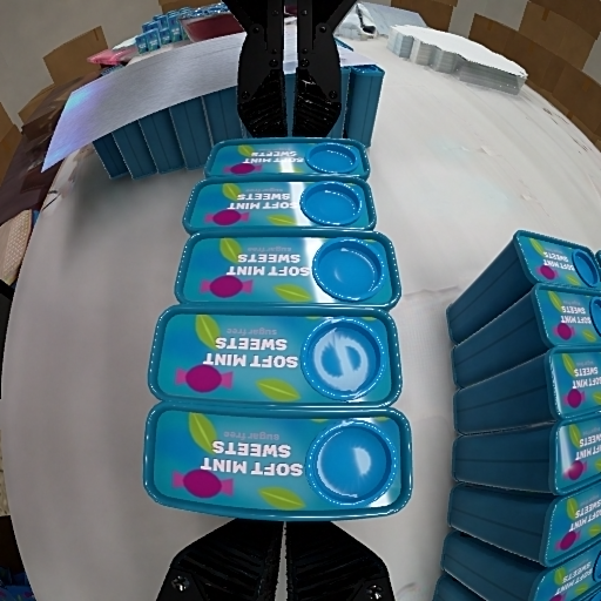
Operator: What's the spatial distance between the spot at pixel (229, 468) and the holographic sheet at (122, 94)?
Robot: approximately 34.1 centimetres
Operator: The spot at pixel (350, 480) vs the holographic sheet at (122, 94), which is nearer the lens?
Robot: the spot at pixel (350, 480)
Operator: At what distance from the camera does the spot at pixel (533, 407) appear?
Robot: approximately 10.2 centimetres
